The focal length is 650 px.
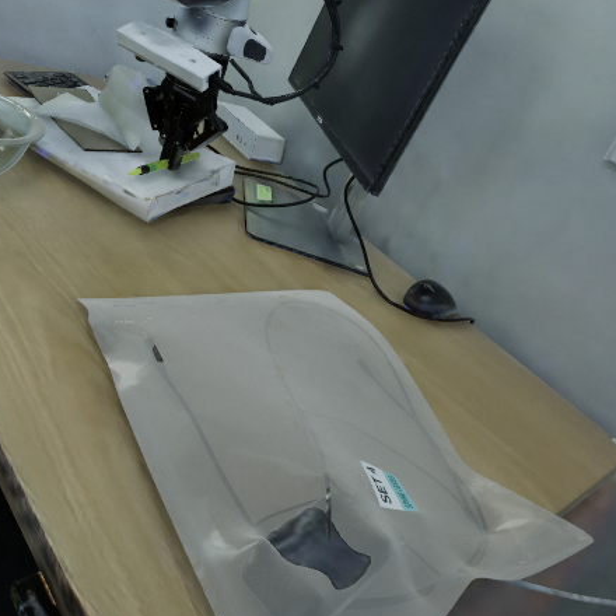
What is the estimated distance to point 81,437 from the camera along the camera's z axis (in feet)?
1.68

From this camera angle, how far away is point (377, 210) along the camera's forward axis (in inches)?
47.83

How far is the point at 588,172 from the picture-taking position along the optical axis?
950mm

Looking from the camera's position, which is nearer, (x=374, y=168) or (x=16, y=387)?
(x=16, y=387)

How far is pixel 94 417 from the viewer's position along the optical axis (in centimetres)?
53.3

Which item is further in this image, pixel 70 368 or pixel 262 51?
pixel 262 51

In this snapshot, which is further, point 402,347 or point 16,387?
point 402,347

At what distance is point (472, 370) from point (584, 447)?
16.1 centimetres

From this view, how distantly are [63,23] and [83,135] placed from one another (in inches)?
18.78

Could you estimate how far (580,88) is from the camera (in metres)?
0.95

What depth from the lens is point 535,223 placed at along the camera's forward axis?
1.01m

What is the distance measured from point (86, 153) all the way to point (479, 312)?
0.67 metres

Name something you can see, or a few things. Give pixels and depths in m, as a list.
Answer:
- crumpled white sheet (119, 101): 0.937 m
- black computer mouse (429, 290): 0.958 m
- small white box (247, 128): 1.237 m
- translucent plastic bag (343, 542): 0.480 m

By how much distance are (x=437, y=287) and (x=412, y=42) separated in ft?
1.17

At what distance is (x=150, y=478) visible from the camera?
19.98 inches

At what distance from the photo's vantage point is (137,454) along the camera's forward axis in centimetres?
52.1

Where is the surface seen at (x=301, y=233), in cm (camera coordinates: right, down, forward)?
(-1.0, -12.0, 102.9)

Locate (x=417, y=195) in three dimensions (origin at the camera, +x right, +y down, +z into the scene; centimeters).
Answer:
(19.5, -20.2, 115.2)
